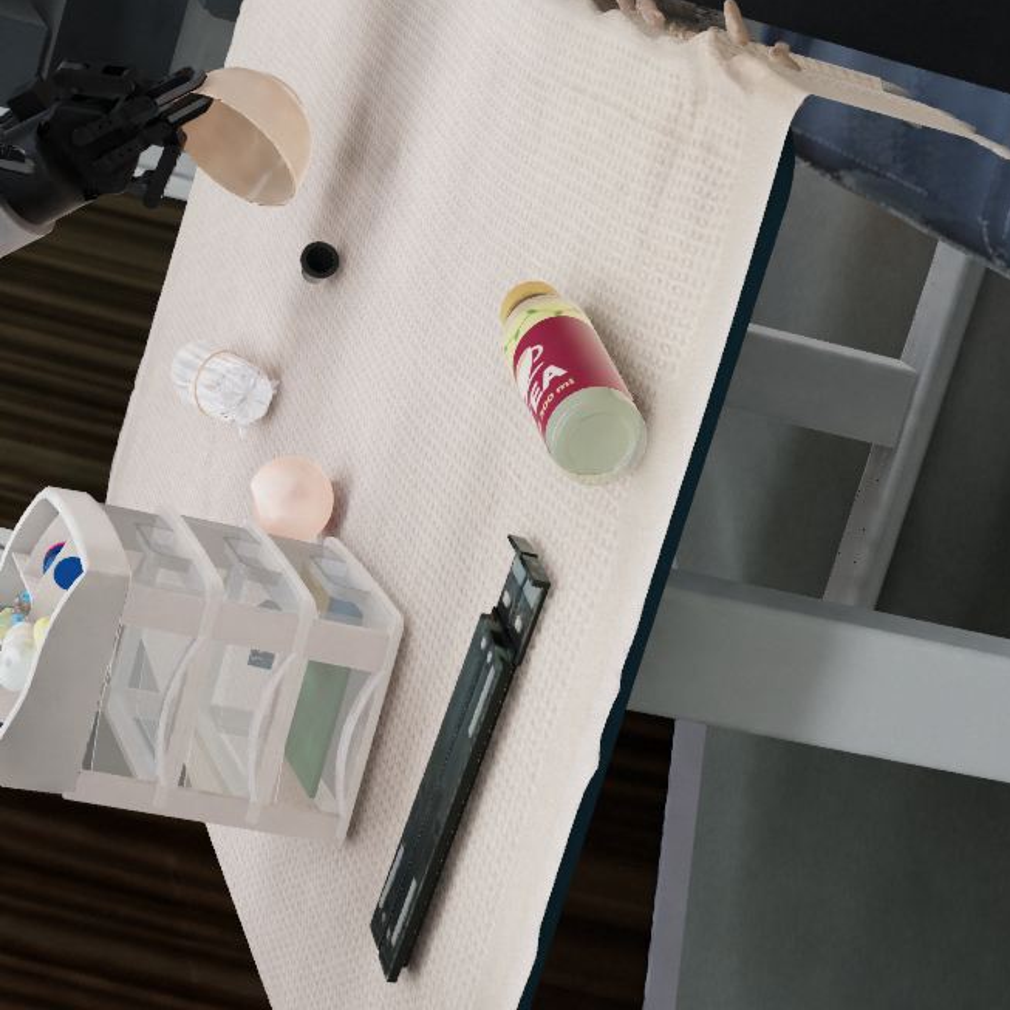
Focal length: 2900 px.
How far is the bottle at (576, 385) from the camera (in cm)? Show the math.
Real span: about 5.3 cm
Opposite edges: (529, 409), (615, 366)
Apparent span = sqrt((615 - 529)^2 + (409 - 366)^2) = 96 px
Distance = focal length * real span / apparent span = 2900 * 5.3 / 96 = 160.1 cm
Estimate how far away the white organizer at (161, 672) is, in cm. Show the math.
Real span: about 22.4 cm
Opposite edges: (41, 638), (384, 697)
Apparent span = sqrt((384 - 41)^2 + (697 - 638)^2) = 348 px
Distance = focal length * real span / apparent span = 2900 * 22.4 / 348 = 186.7 cm
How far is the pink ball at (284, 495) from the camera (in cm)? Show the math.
Real span: about 5.8 cm
Opposite edges: (252, 489), (332, 505)
Apparent span = sqrt((332 - 252)^2 + (505 - 489)^2) = 82 px
Distance = focal length * real span / apparent span = 2900 * 5.8 / 82 = 205.1 cm
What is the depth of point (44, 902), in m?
2.73
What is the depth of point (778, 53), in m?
1.56
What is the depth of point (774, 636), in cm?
173.5
